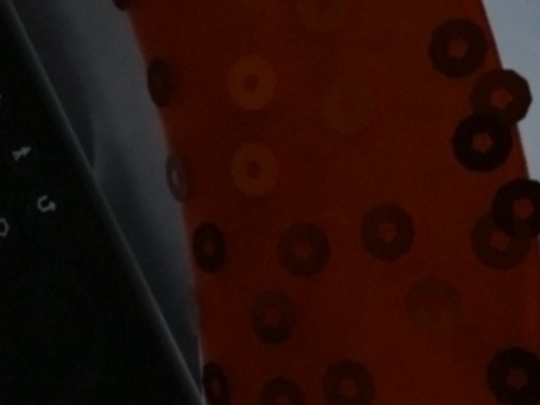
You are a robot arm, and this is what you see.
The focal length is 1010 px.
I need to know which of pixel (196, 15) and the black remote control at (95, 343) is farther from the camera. The black remote control at (95, 343)
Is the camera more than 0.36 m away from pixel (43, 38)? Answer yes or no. No
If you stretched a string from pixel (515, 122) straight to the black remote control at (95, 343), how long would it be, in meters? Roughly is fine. ~0.13 m
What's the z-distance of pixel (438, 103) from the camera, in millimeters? ~79 mm
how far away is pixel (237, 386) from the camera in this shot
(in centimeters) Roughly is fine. ~9 cm
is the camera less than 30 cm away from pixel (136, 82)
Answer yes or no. Yes
